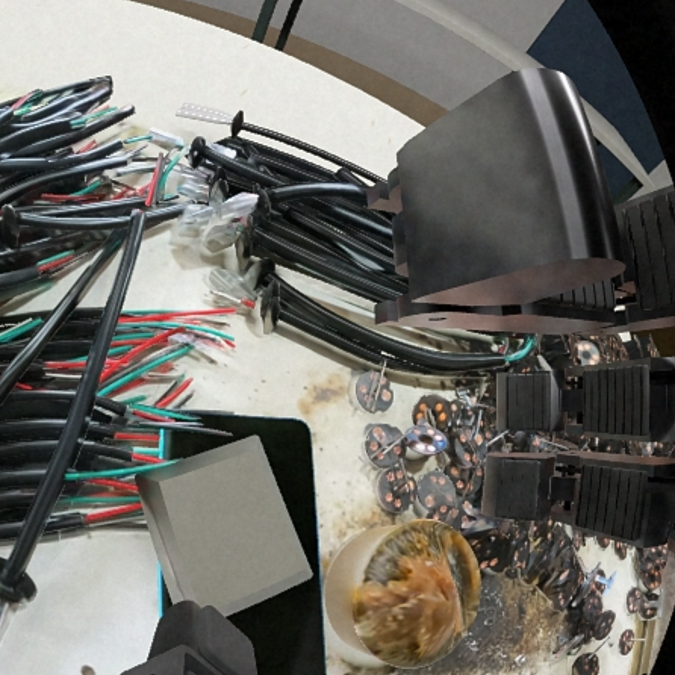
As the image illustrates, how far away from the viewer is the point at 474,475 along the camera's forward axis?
0.228 m

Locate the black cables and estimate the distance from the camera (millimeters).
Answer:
(304, 194), 244 millimeters

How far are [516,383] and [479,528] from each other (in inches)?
4.45

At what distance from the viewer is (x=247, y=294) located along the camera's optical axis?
22.8cm

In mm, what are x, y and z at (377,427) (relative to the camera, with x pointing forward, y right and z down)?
(228, 23, 50)

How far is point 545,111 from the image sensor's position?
0.036 m

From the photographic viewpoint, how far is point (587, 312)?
6.8 centimetres

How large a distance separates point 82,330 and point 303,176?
181 millimetres

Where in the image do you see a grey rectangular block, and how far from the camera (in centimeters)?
[238, 498], 15.2 centimeters

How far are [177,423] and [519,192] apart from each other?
17.3cm

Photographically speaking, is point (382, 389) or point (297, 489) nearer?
point (297, 489)

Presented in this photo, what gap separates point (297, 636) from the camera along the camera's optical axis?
153mm

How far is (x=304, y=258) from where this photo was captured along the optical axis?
0.234 meters

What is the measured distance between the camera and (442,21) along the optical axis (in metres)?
1.111

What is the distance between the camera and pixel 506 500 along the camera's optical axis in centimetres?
13.2

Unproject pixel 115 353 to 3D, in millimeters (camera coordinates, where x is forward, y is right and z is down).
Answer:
(184, -108, 7)

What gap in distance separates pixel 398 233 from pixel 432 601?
147mm

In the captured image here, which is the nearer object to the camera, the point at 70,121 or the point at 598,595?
the point at 70,121

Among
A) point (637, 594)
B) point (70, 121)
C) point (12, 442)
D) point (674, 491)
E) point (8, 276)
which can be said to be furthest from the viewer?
point (637, 594)
